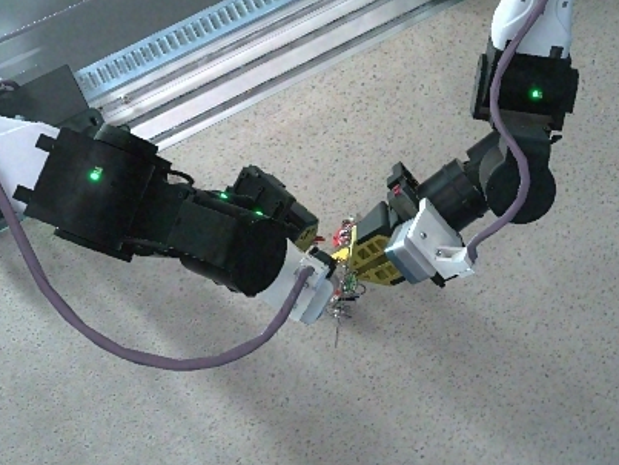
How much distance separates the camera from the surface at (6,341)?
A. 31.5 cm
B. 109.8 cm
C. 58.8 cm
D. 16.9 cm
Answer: B
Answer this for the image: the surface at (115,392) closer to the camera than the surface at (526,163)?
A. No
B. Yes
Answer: A
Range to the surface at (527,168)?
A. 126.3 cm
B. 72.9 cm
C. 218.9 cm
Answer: B
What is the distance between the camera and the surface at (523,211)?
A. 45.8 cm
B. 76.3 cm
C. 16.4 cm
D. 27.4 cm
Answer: B
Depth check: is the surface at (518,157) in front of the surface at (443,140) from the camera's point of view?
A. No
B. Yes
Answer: B
